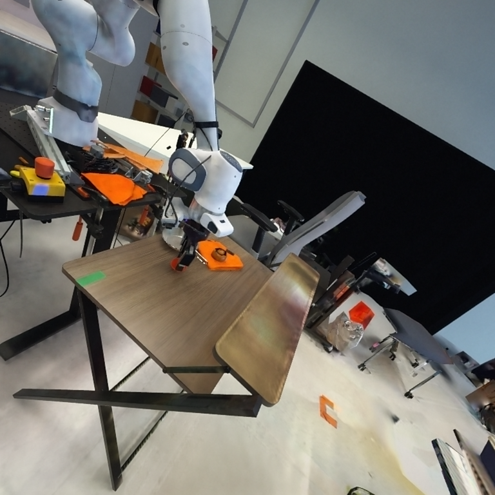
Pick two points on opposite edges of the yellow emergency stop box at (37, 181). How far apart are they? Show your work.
Physical span ≈ 10.7 cm
Endpoints: (37, 158), (37, 202)
Span in the image = 202 − 158 = 44 px
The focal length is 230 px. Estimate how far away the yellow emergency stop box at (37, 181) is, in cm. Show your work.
Distance = focal length × physical span ÷ span in the image = 230 × 10.7 ÷ 44 = 55.9 cm
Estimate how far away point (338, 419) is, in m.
1.480
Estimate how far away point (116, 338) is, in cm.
116.6
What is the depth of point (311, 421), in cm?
137.4
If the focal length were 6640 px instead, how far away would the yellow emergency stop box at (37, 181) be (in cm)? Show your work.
Distance = focal length × physical span ÷ span in the image = 6640 × 10.7 ÷ 44 = 1614.7 cm
